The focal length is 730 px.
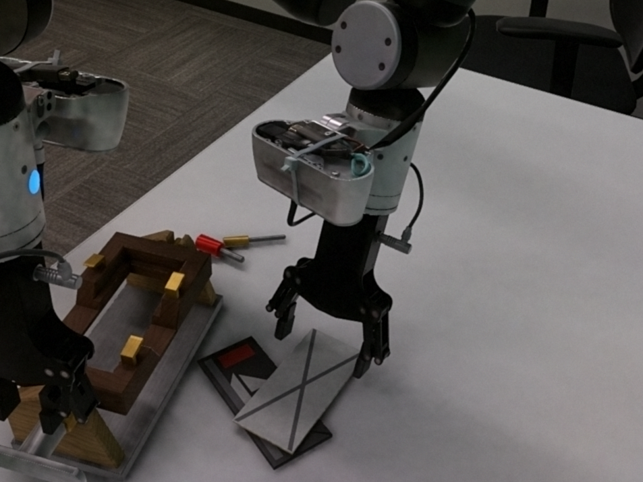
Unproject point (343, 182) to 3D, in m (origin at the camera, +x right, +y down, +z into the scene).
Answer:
(0.013, -0.035, 0.441)

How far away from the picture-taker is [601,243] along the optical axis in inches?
31.27

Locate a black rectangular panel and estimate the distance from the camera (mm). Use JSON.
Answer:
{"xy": [241, 379], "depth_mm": 619}

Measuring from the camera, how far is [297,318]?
683 mm

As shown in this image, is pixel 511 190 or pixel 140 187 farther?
pixel 140 187

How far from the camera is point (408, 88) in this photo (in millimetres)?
533

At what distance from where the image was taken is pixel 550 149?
0.936m

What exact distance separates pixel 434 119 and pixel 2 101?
718 mm

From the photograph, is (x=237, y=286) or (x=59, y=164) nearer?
(x=237, y=286)

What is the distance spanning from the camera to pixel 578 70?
1740mm

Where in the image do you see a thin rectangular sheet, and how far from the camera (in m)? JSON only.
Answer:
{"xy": [324, 368], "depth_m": 0.632}

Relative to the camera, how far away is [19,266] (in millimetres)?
383

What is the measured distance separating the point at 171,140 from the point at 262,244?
1.602 m

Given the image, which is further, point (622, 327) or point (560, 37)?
point (560, 37)

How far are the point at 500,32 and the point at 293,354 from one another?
103.4 cm

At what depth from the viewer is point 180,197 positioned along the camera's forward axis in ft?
2.679

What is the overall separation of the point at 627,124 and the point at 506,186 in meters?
0.256

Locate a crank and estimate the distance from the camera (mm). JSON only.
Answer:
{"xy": [56, 471], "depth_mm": 466}

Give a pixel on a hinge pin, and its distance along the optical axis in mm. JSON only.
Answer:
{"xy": [233, 242], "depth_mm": 750}

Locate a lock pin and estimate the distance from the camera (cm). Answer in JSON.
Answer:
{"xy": [204, 244], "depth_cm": 73.7}

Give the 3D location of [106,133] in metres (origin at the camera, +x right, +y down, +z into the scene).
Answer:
(-0.122, -0.062, 0.418)

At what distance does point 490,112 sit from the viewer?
1.003 meters
